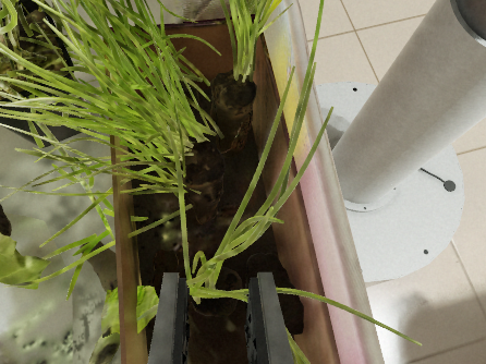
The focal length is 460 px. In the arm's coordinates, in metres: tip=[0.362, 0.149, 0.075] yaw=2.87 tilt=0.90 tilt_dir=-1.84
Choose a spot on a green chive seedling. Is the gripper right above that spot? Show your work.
Green chive seedling: at (205, 292)
Spot straight below the gripper: (210, 322)
Error right in the image ≈ -0.003 m
Error up in the image ≈ 0.011 m
Image right, in the arm's axes = (cos(yaw), sin(yaw)) = (cos(2.87), sin(2.87)) = (-0.963, 0.268)
Image up, in the arm's axes = (-sin(yaw), cos(yaw)) = (-0.268, -0.963)
Move = error right × image right + error up × image up = -0.003 × (-0.963, 0.268) + 0.011 × (-0.268, -0.963) = (0.000, -0.011) m
Target = tip + move = (0.362, 0.149) + (0.000, -0.011) = (0.362, 0.138) m
Length of the move = √(0.000² + (-0.011)²) = 0.011 m
Lined up (within 0.02 m)? 0.011 < 0.02, so yes
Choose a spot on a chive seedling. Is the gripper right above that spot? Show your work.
Chive seedling: at (227, 88)
Spot straight below the gripper: (210, 322)
Error right in the image ≈ 0.009 m
Error up in the image ≈ 0.124 m
Image right, in the arm's axes = (cos(yaw), sin(yaw)) = (cos(2.87), sin(2.87)) = (-0.963, 0.268)
Image up, in the arm's axes = (-sin(yaw), cos(yaw)) = (-0.268, -0.963)
Move = error right × image right + error up × image up = 0.009 × (-0.963, 0.268) + 0.124 × (-0.268, -0.963) = (-0.042, -0.117) m
Target = tip + move = (0.362, 0.149) + (-0.042, -0.117) = (0.320, 0.032) m
Length of the move = √((-0.042)² + (-0.117)²) = 0.124 m
Lined up (within 0.02 m)? 0.124 ≥ 0.02, so no
